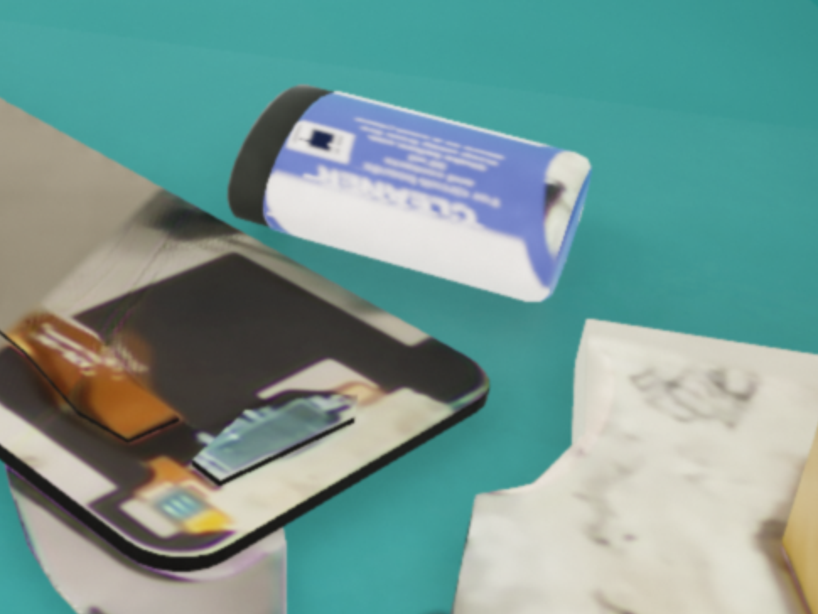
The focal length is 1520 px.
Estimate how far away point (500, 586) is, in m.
0.18
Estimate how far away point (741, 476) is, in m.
0.20
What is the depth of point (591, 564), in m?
0.18
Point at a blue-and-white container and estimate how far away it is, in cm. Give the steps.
Pixel: (461, 189)
Endpoints: (280, 151), (574, 233)
Apparent size = √((574 - 280)² + (233 - 151)²) = 305 px
True size ≈ 5.0 cm
Depth = focal length · true size / apparent size = 1520 · 5.0 / 305 = 24.9 cm
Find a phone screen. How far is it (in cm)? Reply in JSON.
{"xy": [231, 380], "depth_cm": 21.4}
